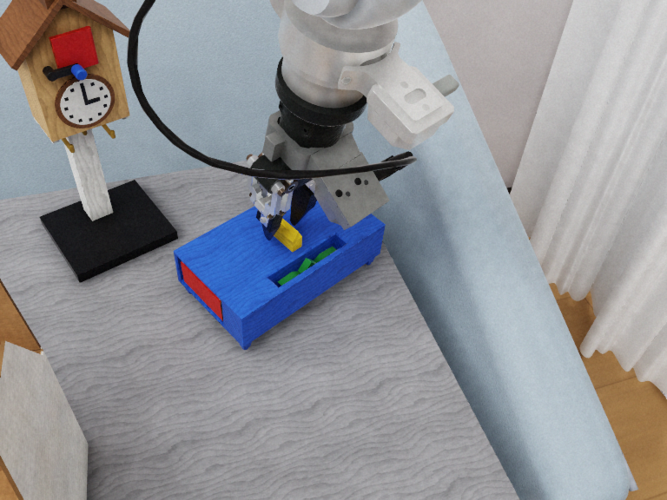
Tell me the distance from the viewpoint to the clock stand at x=100, y=212. A rough figure will do. Answer: 27 inches
What's the depth to the point at x=36, y=56? A rough figure will do. Answer: 19 inches
At what distance from the camera does the point at x=401, y=172 appear? A rough figure will do. Answer: 29 inches
How much distance separates the camera from the point at x=594, y=232? A rough figure will do. Answer: 51 inches
